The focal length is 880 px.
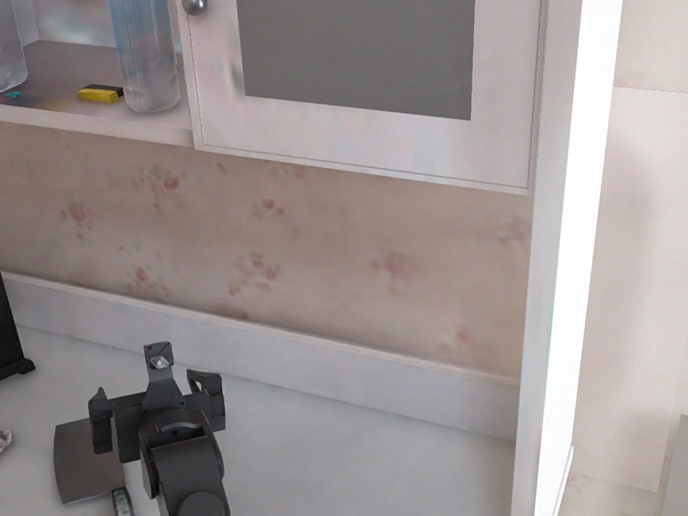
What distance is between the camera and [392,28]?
0.77 meters

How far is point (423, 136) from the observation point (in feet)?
2.64

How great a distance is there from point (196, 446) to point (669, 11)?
66.8 cm

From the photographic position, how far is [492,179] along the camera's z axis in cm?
79.8

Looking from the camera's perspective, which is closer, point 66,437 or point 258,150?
point 258,150

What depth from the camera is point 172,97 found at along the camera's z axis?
3.186ft

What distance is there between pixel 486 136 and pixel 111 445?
0.53m

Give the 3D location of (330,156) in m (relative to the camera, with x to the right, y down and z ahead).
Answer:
(-0.013, -0.098, 0.852)

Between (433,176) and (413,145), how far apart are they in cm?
3.5

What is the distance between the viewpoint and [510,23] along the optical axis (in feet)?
2.37

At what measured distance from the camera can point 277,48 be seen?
0.82m

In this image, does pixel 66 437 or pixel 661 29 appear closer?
pixel 661 29

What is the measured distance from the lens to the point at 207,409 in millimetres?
975

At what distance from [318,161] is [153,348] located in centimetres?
25.9

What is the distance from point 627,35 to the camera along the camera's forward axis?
3.142 ft

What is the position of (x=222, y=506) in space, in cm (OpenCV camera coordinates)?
(-11.5, 23.6, 84.4)

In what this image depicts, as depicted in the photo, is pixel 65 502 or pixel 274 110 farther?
pixel 65 502

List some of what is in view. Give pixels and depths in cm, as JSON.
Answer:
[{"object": "yellow black block", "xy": [89, 89], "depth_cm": 101.5}]
